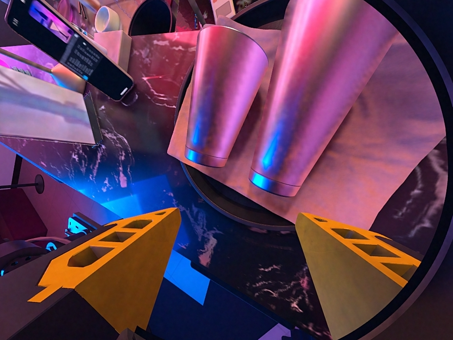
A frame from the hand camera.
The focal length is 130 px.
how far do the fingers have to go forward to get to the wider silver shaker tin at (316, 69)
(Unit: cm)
~5.3 centimeters
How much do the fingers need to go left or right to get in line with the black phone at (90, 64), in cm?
28.1 centimeters left
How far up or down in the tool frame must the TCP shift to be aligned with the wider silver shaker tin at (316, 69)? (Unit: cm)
9.7 centimeters up
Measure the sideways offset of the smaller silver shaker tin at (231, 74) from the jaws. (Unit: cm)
0.8 centimeters left
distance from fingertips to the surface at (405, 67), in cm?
~21.6 centimeters
